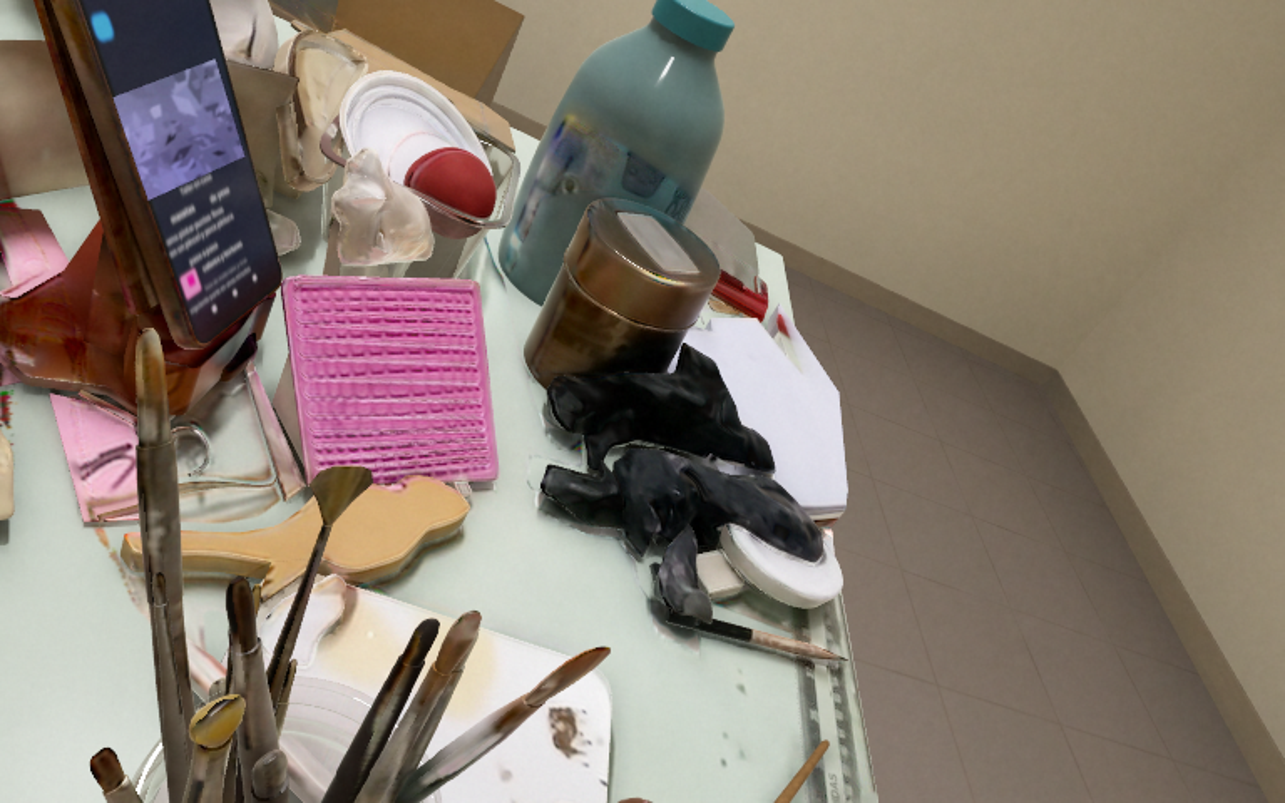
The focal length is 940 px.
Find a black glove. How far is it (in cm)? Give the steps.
Position in the image: (663, 420)
Edge pixels: (547, 404), (737, 408)
Apparent size = √((737 - 547)² + (408 - 404)²) = 190 px
Physical size ≈ 11.3 cm
Depth = focal length × physical size / apparent size = 940 × 11.3 / 190 = 55.9 cm
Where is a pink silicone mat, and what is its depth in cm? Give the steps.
Position in the image: (382, 397)
Edge pixels: (379, 277), (400, 479)
Apparent size = √((400 - 379)² + (479 - 277)²) = 203 px
Physical size ≈ 9.5 cm
Depth = focal length × physical size / apparent size = 940 × 9.5 / 203 = 44.0 cm
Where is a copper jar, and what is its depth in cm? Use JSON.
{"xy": [618, 345], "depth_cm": 52.5}
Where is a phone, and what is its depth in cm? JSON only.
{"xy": [191, 245], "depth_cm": 37.8}
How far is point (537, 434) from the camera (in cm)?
51.9
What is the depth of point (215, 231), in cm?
39.2
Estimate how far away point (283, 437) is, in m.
0.43
